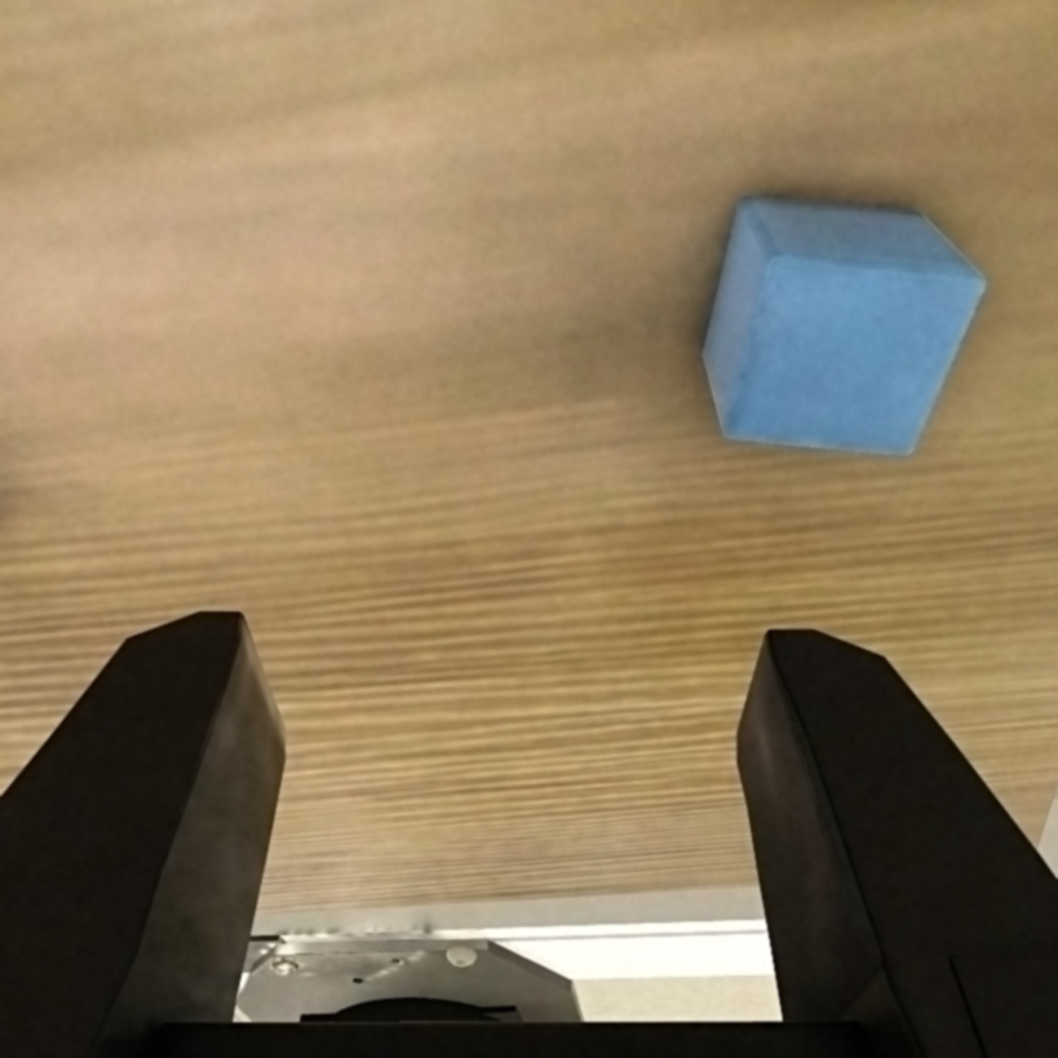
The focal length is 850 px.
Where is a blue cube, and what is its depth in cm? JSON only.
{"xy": [810, 276], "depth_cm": 11.2}
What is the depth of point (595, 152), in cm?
12.9
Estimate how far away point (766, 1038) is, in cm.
6.3
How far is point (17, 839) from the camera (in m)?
0.065
